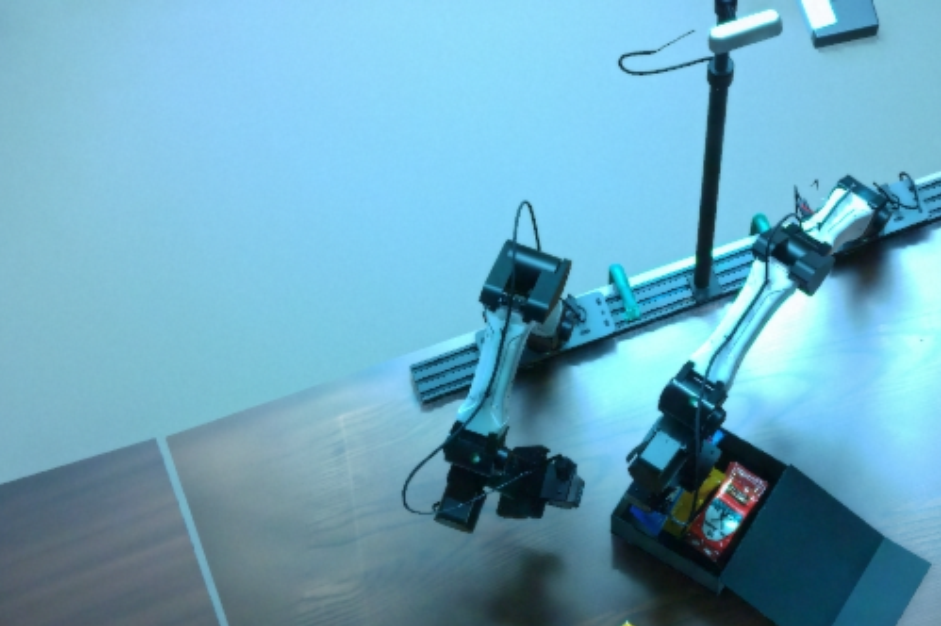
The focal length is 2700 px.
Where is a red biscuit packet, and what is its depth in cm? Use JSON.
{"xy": [715, 545], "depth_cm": 383.0}
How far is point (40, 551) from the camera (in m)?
3.898
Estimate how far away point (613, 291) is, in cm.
401.0
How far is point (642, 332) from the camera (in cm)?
398.8
